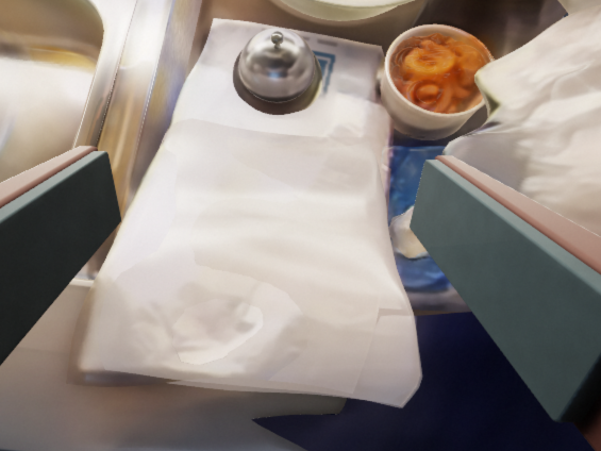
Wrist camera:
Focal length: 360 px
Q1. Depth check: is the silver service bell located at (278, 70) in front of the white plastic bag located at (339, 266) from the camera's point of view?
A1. No

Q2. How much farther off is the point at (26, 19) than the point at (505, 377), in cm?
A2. ~11.5 cm

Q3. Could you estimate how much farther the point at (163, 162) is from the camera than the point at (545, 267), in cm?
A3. ~23.3 cm

